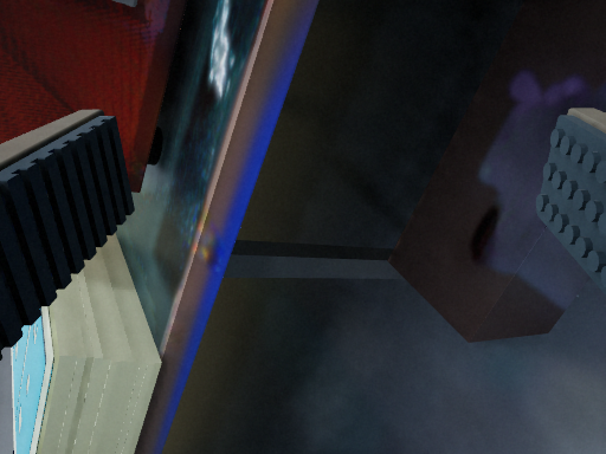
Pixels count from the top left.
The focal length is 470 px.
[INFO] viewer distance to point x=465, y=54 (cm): 98
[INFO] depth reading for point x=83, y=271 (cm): 30
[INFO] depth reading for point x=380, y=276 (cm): 84
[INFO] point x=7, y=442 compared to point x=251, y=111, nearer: point x=251, y=111
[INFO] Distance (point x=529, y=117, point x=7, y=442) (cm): 113
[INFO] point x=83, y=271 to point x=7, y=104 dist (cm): 11
